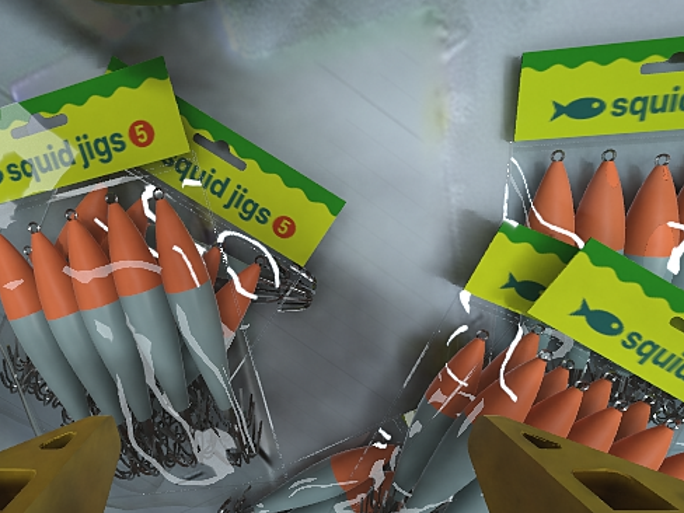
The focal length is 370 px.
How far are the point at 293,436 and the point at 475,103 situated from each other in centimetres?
17.2

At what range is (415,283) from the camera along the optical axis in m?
0.170

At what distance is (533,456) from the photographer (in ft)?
0.280

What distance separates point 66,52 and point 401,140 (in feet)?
0.464

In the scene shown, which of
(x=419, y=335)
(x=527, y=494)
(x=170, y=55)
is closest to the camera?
(x=527, y=494)

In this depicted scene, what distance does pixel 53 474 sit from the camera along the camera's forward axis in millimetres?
61

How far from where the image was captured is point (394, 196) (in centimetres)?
15.9

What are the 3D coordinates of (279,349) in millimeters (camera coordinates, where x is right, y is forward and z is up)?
(-31, 174, -45)

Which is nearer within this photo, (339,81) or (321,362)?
(339,81)

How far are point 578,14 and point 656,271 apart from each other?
9.4cm

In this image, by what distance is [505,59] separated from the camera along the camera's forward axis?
0.149 meters

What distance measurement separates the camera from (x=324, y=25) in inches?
5.50

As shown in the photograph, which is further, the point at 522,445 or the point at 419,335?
the point at 419,335

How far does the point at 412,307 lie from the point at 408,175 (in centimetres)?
5.8

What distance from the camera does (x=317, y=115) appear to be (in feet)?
0.485

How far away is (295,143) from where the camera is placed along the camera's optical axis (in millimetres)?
150

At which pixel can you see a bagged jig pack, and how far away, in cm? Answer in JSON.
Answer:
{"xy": [72, 180], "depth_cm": 10.9}

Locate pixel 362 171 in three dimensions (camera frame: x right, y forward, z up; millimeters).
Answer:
(7, 155, 35)
